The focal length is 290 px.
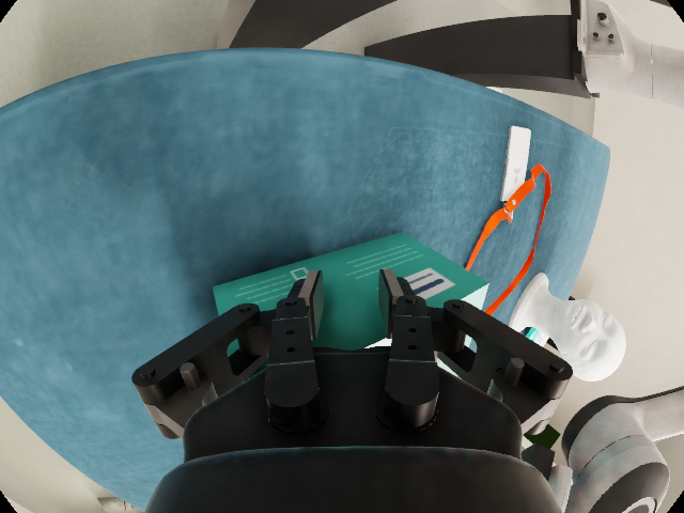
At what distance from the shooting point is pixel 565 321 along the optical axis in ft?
1.27

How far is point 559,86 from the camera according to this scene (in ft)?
1.28

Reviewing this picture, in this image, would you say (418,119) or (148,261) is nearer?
(148,261)

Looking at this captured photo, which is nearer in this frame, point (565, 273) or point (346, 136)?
point (346, 136)

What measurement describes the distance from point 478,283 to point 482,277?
0.711 ft

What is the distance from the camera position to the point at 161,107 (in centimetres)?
12.0

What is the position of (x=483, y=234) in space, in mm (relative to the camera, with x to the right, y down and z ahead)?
(168, -26, 310)

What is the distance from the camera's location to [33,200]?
0.10 m

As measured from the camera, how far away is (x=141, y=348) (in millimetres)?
169

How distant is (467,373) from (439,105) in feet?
0.69

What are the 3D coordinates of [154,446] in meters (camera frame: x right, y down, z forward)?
(-0.198, 0.200, 0.208)

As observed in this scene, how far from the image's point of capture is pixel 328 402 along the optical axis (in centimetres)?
6.3

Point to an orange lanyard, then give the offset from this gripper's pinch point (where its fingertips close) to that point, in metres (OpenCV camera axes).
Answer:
(492, 221), offset (0.174, -0.060, 0.154)

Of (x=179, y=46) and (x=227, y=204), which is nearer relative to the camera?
(x=227, y=204)

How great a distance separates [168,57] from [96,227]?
10.6cm

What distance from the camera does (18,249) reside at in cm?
9.6

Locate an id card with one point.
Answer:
(516, 150)

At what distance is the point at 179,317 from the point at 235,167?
0.367 ft

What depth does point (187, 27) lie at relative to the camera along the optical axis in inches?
21.23
